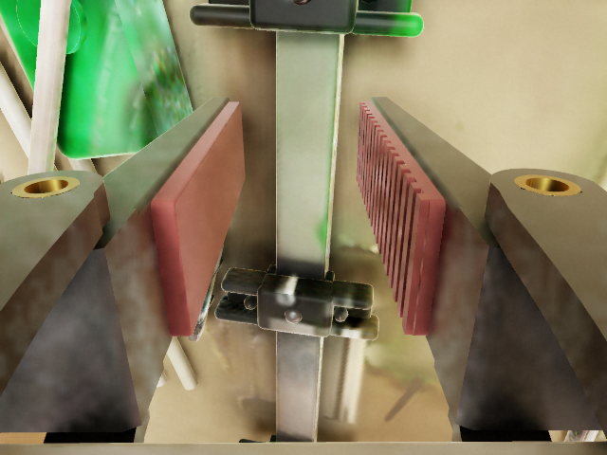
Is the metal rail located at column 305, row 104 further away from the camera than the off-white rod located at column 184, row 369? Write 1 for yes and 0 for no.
0
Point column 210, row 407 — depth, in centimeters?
21.3 cm.
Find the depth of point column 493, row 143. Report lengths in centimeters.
13.3 cm.
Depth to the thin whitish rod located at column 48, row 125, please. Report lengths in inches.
4.6 in.
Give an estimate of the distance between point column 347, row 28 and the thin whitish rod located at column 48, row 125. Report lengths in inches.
3.0 in.
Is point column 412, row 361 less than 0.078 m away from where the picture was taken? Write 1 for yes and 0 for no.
0
